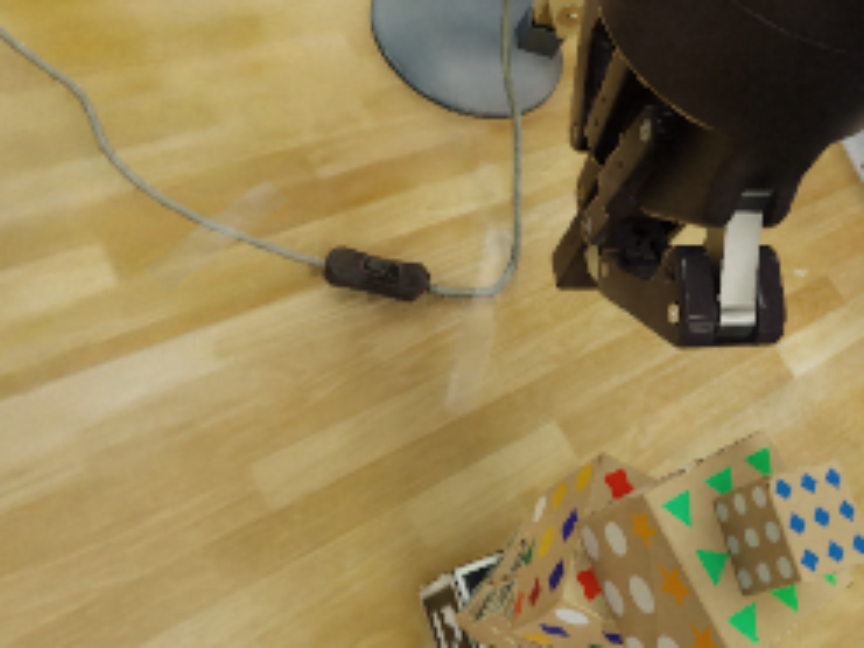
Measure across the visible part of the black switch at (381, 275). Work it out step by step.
Physical size ≈ 6.1 cm
Endpoints: (325, 263), (429, 286)
Size in the image = √((429 − 325)² + (286 − 263)²) = 107 px
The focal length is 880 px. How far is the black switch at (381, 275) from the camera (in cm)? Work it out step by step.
Distance from the camera = focal length × physical size / size in the image = 880 × 6.1 / 107 = 50.2 cm
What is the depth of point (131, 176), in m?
0.49
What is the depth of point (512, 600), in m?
0.35
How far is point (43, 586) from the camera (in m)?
0.39
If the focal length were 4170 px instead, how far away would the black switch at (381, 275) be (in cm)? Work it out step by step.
Distance from the camera = focal length × physical size / size in the image = 4170 × 6.1 / 107 = 237.7 cm
